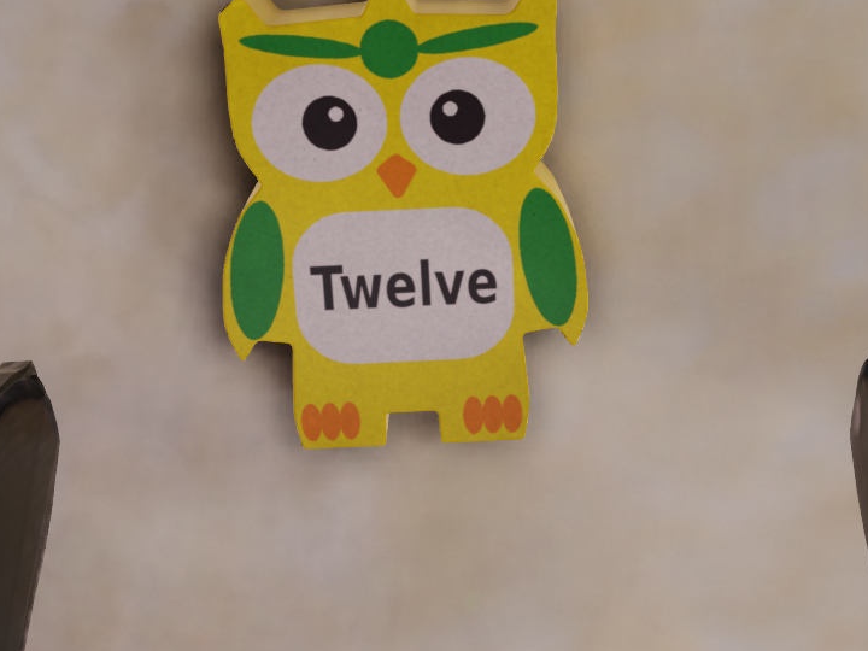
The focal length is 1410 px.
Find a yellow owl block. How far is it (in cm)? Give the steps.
Location: (444, 125)
Endpoints: (237, 218), (566, 203)
Size in the image = sqrt((566 - 237)**2 + (218 - 203)**2) = 329 px
Physical size ~ 4.9 cm
Depth = focal length * physical size / size in the image = 1410 * 4.9 / 329 = 21.0 cm
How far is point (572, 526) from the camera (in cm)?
24.6
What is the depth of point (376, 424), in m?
0.220
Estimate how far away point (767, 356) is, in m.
0.237
